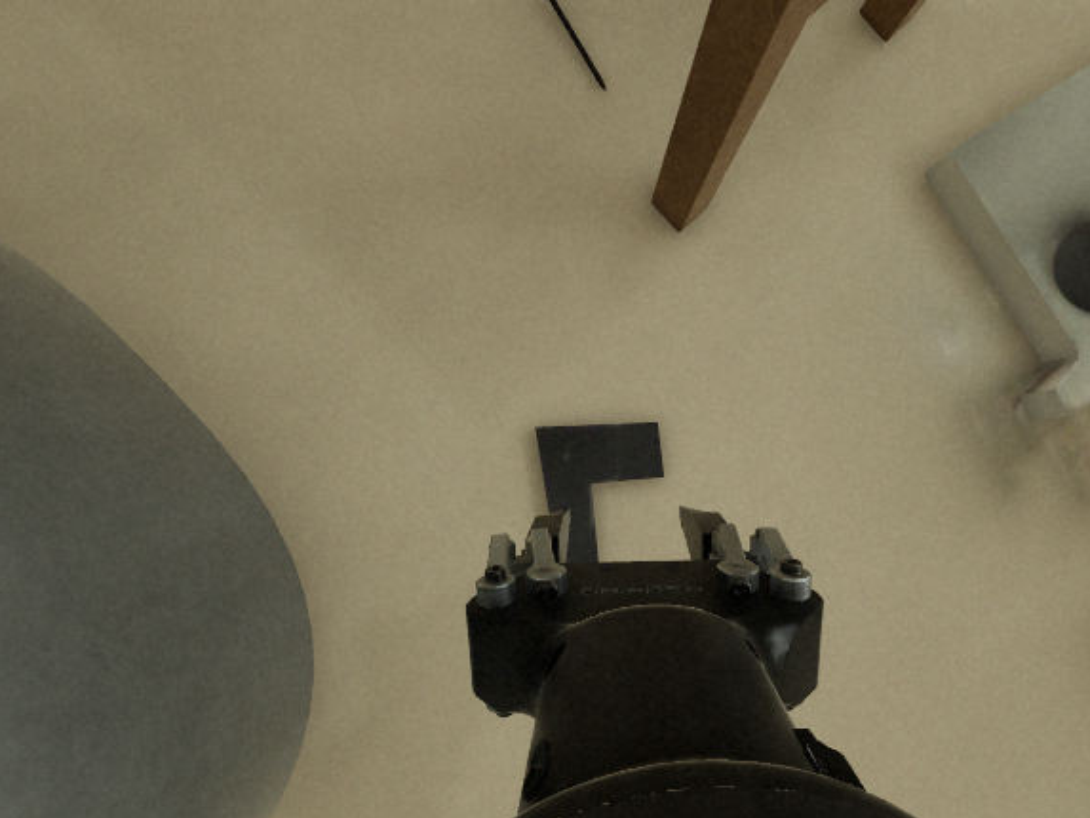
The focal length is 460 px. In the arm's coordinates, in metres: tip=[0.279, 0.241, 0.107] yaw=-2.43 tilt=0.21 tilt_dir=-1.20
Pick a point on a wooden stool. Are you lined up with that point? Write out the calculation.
Wooden stool: at (718, 111)
Where the gripper would land: (604, 493)
Gap right in the picture ≈ 0.060 m
Gap up in the picture ≈ 0.221 m
Picture right, in the arm's axes = (cos(yaw), sin(yaw)) = (cos(-2.43), sin(-2.43)) = (-0.757, -0.653)
Picture up, in the arm's axes = (-sin(yaw), cos(yaw)) = (0.653, -0.757)
Move = gap right × picture right + gap up × picture up = 0.060 × (-0.757, -0.653) + 0.221 × (0.653, -0.757) = (0.099, -0.206) m
Target = tip + move = (0.279, 0.241) + (0.099, -0.206) = (0.378, 0.035) m
Distance to move = √(0.099² + (-0.206)²) = 0.229 m
Lined up (within 0.02 m)? 0.229 ≥ 0.02, so no
